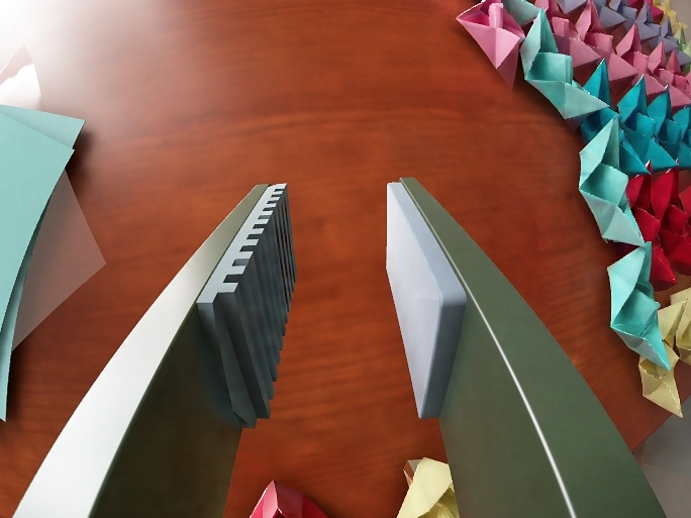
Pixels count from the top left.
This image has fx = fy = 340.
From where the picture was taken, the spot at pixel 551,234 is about 156mm away.
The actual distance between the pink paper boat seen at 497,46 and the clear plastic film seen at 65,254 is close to 239mm.
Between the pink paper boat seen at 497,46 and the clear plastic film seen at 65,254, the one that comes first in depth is the clear plastic film.
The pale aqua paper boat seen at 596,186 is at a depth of 155mm.
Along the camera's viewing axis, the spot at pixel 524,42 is 165mm out.
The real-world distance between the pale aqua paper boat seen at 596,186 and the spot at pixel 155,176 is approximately 224mm.
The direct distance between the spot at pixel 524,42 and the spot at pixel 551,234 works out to 123mm.
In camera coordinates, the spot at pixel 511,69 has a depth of 154mm.
